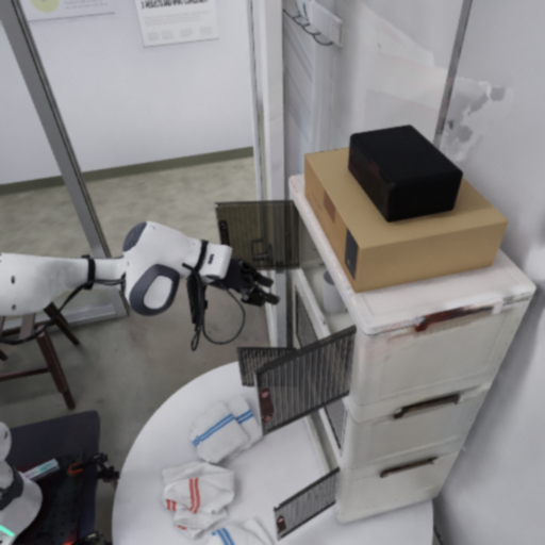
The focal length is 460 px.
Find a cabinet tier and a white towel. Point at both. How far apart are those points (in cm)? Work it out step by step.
Cabinet tier: at (427, 430), depth: about 99.8 cm
White towel: at (231, 429), depth: about 142.0 cm
Offset across the image: about 48.6 cm
Depth offset = 142.0 - 99.8 = 42.2 cm
Total distance = sqrt(offset across the image^2 + depth offset^2) = sqrt(48.6^2 + 42.2^2) = 64.4 cm
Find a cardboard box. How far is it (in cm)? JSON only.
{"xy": [340, 212], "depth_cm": 76.2}
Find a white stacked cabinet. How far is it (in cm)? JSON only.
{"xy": [366, 493], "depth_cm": 115.5}
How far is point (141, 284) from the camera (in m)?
0.86
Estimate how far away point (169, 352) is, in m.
2.64
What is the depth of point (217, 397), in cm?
156.1
